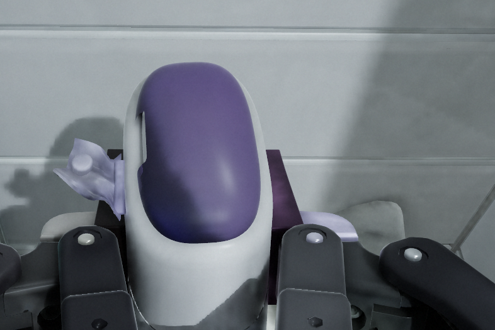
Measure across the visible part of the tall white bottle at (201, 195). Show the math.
True size: about 3.7 cm
Edge pixels: (81, 195), (272, 195)
Apparent size = 272 - 81 = 191 px
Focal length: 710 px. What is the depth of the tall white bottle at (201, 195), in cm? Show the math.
Distance from the camera = focal length * true size / apparent size = 710 * 3.7 / 191 = 13.8 cm
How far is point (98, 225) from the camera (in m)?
0.149
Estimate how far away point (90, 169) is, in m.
0.144
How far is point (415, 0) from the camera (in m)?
0.234
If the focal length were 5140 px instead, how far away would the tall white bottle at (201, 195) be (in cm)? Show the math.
Distance from the camera = focal length * true size / apparent size = 5140 * 3.7 / 191 = 99.6 cm
